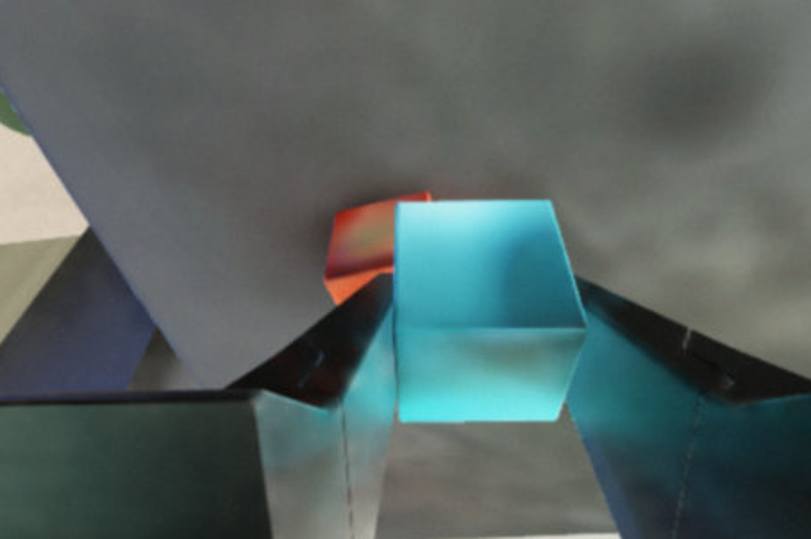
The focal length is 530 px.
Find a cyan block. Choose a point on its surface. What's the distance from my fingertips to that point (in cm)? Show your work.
Where the fingertips would meet: at (460, 296), depth ≈ 11.1 cm
Cyan block: at (467, 273), depth ≈ 8.8 cm
Forward = object depth − fingertip depth = 8.8 − 11.1 = -2.3 cm
Right of the fingertips ≈ -0.1 cm
Down from the fingertips ≈ -0.8 cm
Straight-line distance = √(forward² + right² + down²) = √((-2.3)² + (-0.1)² + (-0.8)²) = 2.4 cm
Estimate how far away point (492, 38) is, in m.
0.131
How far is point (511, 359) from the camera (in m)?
0.085
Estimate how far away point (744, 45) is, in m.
0.131
